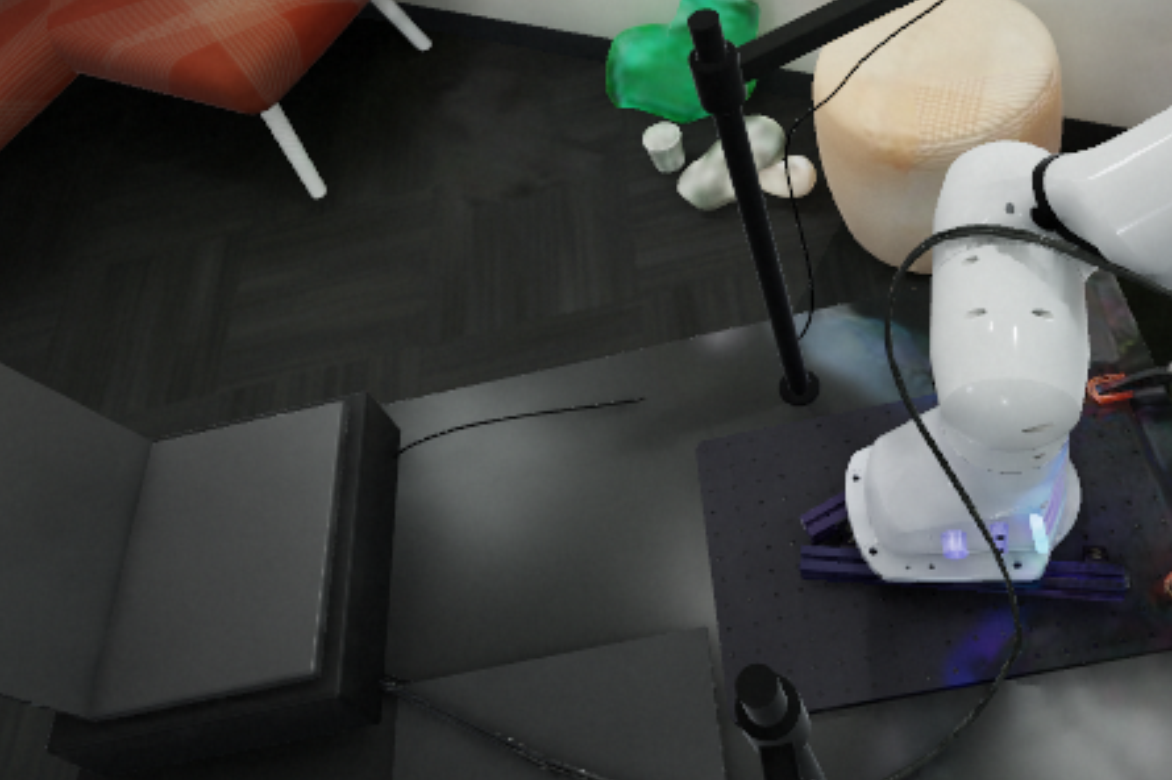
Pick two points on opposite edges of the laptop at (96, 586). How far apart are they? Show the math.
Real size ≈ 31.0 cm
Endpoints: (79, 718), (119, 424)
Size in pixels = √((119 - 79)² + (718 - 424)²) = 297 px
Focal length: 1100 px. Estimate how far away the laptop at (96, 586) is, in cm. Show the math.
Depth = focal length × real size / size in pixels = 1100 × 31.0 / 297 = 114.8 cm
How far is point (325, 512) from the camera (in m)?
1.15
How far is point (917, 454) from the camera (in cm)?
101.3
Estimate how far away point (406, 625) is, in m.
1.17
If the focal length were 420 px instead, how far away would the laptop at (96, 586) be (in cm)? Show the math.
Depth = focal length × real size / size in pixels = 420 × 31.0 / 297 = 43.8 cm
